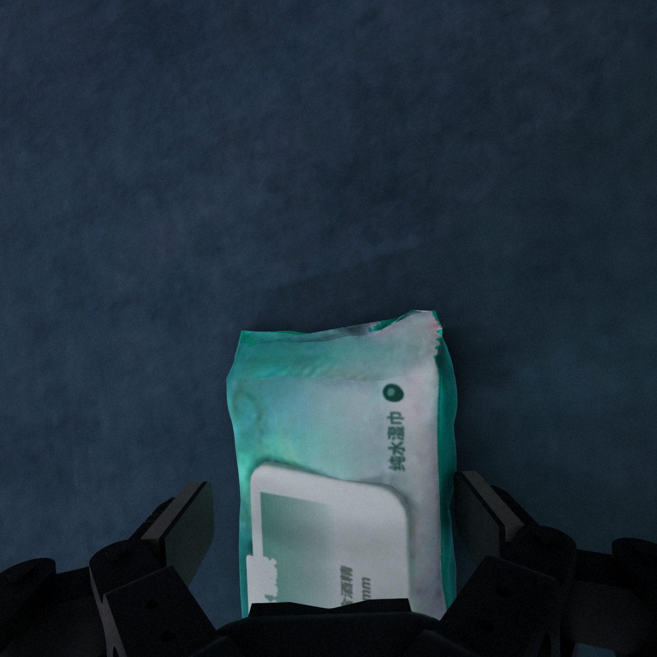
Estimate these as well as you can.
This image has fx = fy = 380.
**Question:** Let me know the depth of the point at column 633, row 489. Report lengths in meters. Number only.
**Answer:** 0.152

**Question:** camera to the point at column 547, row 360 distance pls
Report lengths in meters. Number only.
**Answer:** 0.159

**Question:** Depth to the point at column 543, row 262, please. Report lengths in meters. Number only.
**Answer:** 0.159

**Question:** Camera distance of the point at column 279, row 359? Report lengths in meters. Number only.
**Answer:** 0.158

